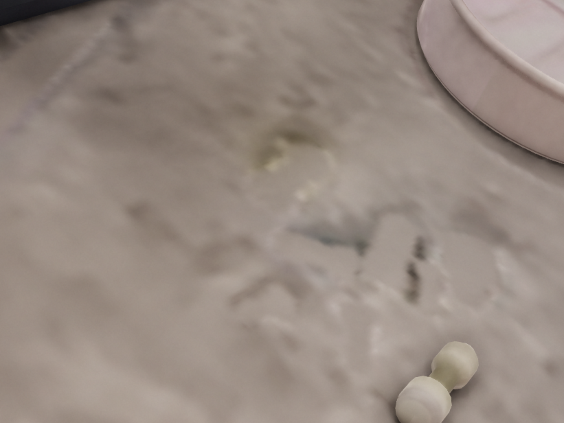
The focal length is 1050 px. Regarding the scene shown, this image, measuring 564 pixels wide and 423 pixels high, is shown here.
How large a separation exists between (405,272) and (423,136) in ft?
0.20

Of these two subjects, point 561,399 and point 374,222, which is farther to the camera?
point 374,222

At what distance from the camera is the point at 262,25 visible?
343 mm

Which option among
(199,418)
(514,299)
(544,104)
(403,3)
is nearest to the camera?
(199,418)

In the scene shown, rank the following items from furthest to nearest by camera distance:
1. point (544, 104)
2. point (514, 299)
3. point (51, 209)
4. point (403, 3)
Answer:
point (403, 3) → point (544, 104) → point (514, 299) → point (51, 209)

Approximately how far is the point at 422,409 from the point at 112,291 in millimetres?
77

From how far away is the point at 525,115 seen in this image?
1.093 ft

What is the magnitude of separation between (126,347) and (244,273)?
40 millimetres

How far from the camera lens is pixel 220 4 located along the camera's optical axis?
1.128ft

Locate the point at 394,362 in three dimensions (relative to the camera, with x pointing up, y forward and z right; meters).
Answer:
(-0.038, 0.259, 0.028)

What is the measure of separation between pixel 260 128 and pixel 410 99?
0.06 m

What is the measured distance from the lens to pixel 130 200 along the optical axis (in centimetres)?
27.0

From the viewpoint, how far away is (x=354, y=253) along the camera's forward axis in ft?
0.93

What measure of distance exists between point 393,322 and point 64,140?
0.10m

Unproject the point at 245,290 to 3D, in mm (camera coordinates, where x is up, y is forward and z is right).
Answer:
(-19, 261, -9)

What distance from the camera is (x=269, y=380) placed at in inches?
9.57

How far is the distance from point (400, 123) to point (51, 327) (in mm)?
140

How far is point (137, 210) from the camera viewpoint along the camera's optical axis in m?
0.27

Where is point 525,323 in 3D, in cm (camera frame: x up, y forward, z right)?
(-3.1, 28.4, 6.7)

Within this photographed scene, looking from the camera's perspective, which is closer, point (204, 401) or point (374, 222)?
point (204, 401)

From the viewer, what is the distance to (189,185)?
28.0cm

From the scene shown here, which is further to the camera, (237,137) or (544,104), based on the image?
(544,104)

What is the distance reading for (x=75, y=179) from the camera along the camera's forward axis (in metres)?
0.27
